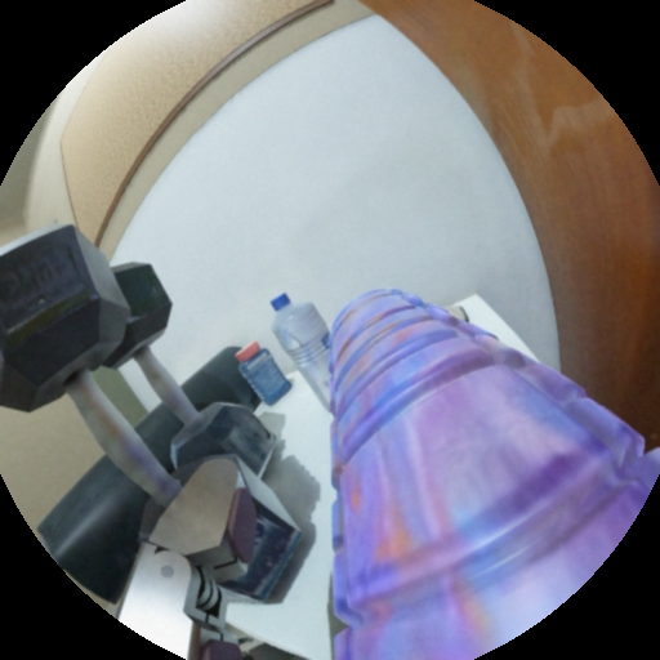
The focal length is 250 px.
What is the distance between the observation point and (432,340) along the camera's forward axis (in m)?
0.11

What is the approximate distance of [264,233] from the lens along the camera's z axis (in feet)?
1.55

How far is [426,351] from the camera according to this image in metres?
0.10

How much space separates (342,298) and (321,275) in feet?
0.20

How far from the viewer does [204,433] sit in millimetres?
246

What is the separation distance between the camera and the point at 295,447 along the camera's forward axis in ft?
1.03

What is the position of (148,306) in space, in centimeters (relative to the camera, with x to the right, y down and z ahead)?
(-20.8, -2.7, 23.1)

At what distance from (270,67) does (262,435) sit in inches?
27.54

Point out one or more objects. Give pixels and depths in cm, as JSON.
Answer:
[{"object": "blue bottle", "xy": [262, 366], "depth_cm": 47.6}]

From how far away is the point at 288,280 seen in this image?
502 mm

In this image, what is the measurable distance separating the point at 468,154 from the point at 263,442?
1.879 ft

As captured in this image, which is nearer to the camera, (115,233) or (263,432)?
(263,432)

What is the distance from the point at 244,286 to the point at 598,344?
718mm

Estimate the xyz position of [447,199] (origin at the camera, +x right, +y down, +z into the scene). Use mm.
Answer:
(210, -232, 364)

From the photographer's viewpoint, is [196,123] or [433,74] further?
[196,123]

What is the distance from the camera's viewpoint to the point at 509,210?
1.103ft

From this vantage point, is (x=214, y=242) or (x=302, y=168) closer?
(x=302, y=168)

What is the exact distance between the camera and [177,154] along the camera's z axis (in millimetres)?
426
